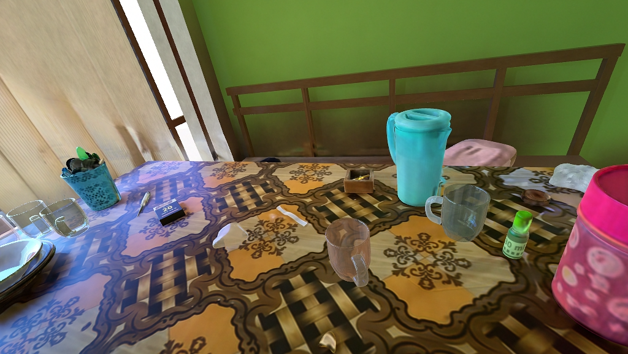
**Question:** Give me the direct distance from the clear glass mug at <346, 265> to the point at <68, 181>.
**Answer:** Roughly 34.0 inches.

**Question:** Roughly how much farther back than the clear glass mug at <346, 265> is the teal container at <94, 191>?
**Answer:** Roughly 14.4 inches.

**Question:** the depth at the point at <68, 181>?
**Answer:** Roughly 29.3 inches.

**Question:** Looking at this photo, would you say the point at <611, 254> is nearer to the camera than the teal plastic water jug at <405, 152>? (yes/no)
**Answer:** Yes.

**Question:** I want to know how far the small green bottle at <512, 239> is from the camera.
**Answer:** Roughly 16.6 inches.

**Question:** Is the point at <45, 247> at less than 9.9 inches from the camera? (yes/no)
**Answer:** No.

